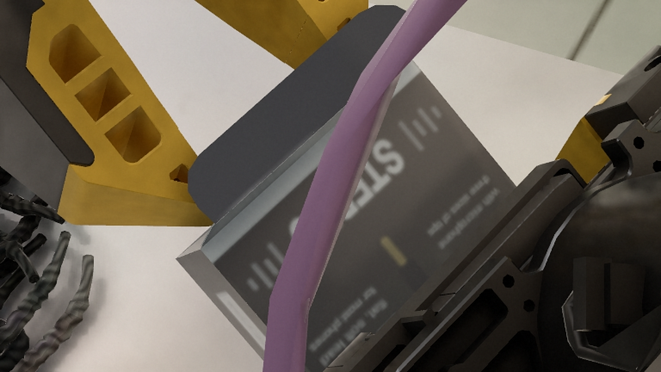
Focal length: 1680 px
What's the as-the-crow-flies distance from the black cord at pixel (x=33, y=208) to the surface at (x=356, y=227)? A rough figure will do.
0.20m
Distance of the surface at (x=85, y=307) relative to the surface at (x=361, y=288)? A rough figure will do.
0.18m
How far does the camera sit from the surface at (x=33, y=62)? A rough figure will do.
0.36m
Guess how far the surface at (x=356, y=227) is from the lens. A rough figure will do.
0.39m
